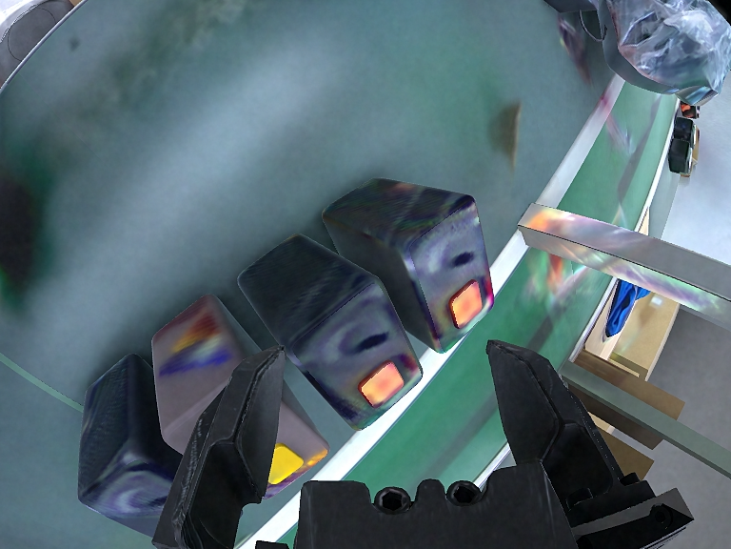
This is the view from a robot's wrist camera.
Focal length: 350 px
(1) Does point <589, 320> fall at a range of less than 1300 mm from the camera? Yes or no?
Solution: yes
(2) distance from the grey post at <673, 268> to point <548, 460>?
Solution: 282 mm
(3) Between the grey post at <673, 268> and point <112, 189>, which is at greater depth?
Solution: the grey post at <673, 268>
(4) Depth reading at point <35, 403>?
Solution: 152 mm
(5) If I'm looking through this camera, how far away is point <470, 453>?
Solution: 532 mm
